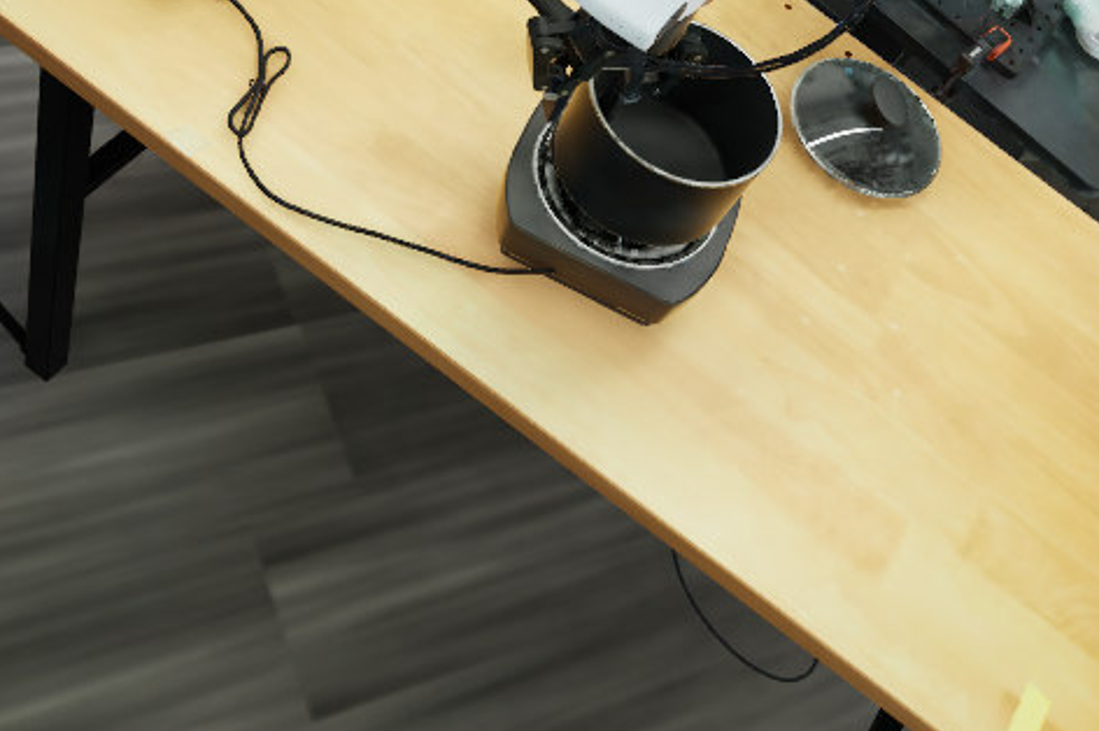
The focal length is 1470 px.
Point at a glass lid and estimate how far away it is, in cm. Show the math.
Location: (885, 122)
Endpoints: (805, 68), (925, 188)
Span in pixels = sqrt((925 - 805)**2 + (188 - 68)**2) = 170 px
Actual span ~ 16.7 cm
Distance from the camera = focal length * actual span / span in pixels = 1470 * 16.7 / 170 = 144.4 cm
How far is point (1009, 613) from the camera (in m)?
1.246
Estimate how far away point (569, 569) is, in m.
1.924
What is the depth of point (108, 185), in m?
1.963
